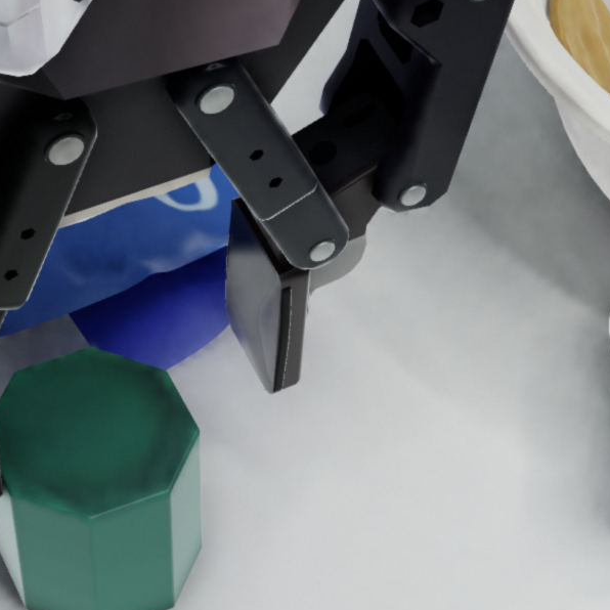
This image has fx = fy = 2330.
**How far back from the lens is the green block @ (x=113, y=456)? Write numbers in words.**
Forty-three centimetres

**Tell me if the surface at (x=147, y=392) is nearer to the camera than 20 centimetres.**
No

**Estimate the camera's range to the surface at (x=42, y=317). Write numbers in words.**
Forty-five centimetres

